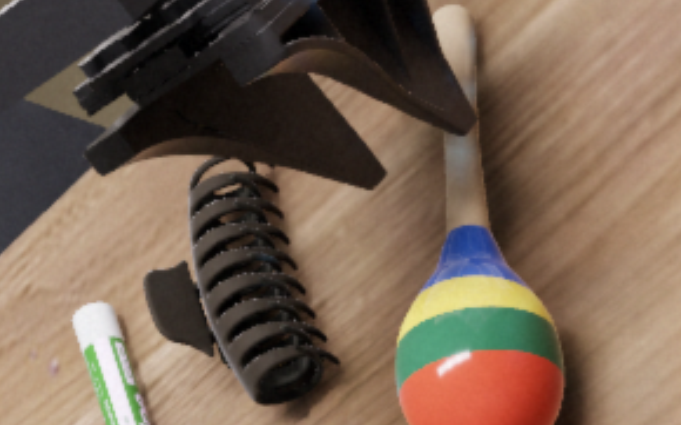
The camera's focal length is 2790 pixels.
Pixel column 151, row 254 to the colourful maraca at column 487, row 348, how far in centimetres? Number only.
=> 25.4
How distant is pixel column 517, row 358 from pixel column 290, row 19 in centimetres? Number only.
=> 14.1
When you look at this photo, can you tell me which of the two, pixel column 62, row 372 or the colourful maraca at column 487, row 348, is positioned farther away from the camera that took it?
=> pixel column 62, row 372
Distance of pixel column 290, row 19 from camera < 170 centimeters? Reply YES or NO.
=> YES
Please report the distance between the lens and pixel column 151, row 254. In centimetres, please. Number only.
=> 114.8
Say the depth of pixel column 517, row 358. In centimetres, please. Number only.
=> 93.0
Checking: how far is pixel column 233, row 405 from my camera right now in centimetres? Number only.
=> 108.8
